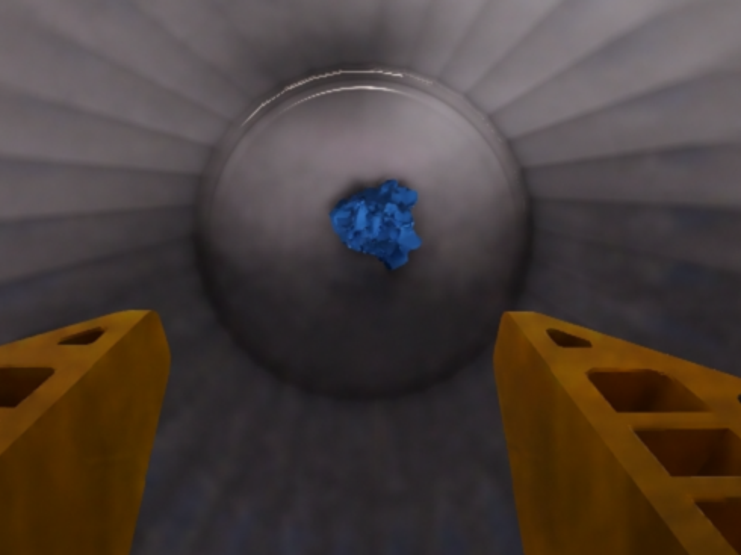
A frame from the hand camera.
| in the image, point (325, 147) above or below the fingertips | Above. |
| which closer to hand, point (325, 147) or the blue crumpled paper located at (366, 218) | The blue crumpled paper located at (366, 218). |
